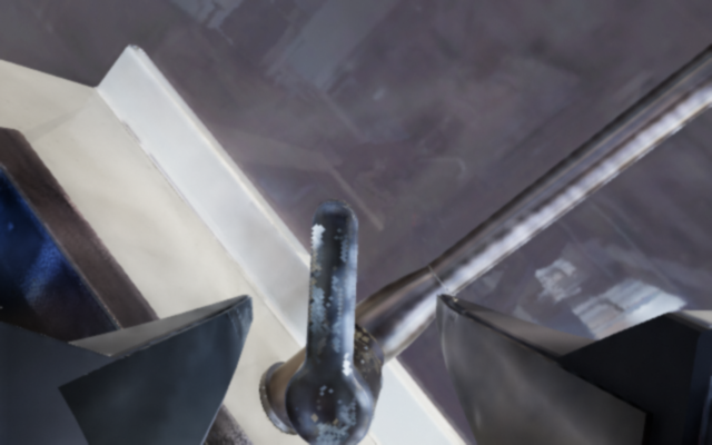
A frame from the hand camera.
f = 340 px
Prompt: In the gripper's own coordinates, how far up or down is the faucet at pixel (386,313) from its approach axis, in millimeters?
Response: 37 down

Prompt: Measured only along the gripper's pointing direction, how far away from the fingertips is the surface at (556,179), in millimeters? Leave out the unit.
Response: 75

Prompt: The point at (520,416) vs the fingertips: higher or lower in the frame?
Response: Lower.

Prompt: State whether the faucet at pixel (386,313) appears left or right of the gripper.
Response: right

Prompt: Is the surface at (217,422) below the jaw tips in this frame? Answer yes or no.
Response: Yes.

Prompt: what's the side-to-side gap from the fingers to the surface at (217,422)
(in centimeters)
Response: 7.3 left

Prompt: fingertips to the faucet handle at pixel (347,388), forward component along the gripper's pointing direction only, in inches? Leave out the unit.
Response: 1.2

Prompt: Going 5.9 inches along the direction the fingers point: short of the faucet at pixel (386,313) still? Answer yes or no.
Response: No.

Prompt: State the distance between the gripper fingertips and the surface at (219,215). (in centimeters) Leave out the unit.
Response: 22.8

